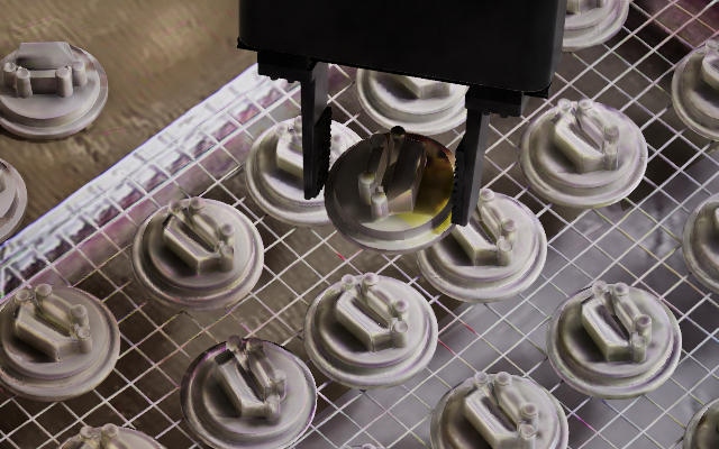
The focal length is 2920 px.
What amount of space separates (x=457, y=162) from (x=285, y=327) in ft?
0.76

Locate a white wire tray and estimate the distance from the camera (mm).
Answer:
(157, 158), 1516 mm

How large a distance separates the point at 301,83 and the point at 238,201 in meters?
0.19

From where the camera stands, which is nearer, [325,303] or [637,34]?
[325,303]

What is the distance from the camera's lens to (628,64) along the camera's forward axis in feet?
5.11

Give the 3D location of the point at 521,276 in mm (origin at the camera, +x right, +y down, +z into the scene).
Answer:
(82, 26, 1475)

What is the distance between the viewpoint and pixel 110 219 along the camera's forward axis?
4.900ft

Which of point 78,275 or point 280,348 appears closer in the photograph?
point 280,348

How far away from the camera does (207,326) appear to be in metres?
1.53

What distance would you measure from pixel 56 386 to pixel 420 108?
0.816ft

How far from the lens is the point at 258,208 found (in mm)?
1575

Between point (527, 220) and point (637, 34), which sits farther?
point (637, 34)

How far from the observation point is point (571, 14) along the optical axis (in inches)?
61.42

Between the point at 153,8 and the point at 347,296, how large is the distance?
11.42 inches

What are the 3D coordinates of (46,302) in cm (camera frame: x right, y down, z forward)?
(-15.3, 3.8, 143.1)

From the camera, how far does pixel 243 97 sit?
60.69 inches

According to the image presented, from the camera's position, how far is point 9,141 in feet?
5.26

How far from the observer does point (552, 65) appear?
50.88 inches

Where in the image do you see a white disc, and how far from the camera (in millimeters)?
(45, 354), 1429 millimeters
